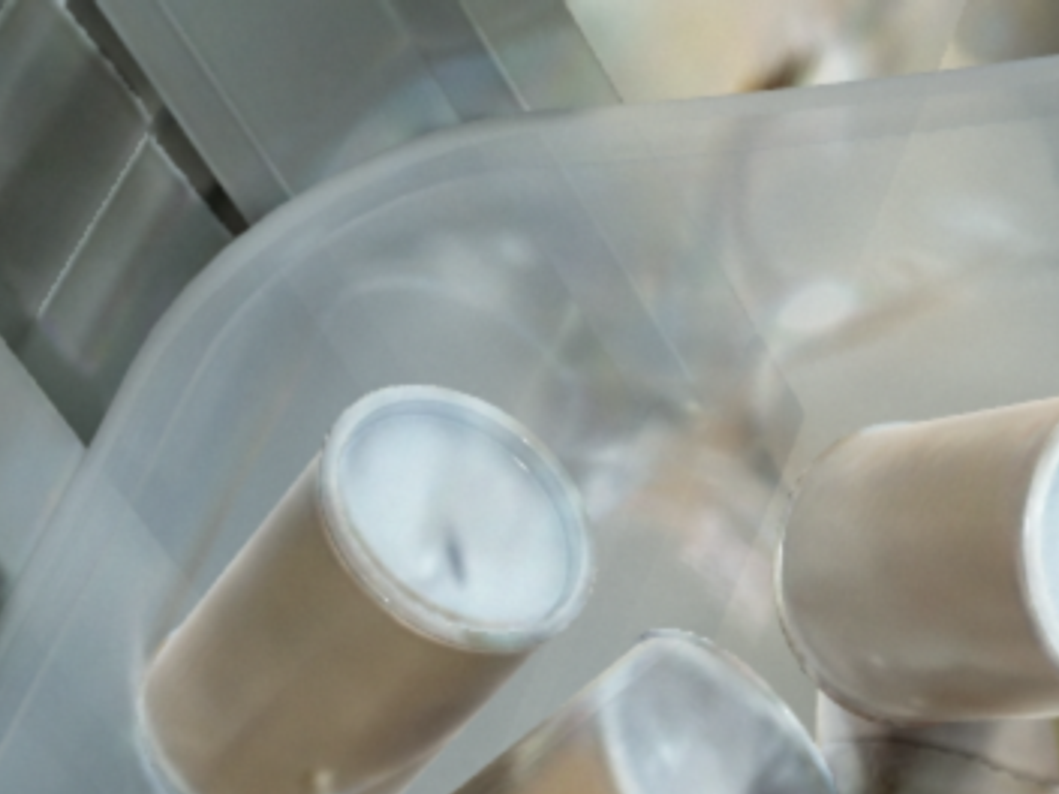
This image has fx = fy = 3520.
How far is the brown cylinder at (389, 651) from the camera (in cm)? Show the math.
True size ≈ 6.1 cm
Edge pixels: (258, 526), (465, 724)
Apparent size = √((465 - 258)² + (724 - 526)²) = 286 px
Depth = focal length · true size / apparent size = 3520 · 6.1 / 286 = 75.1 cm
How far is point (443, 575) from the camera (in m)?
0.73
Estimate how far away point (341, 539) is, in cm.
71.5
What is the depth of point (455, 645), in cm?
71.9
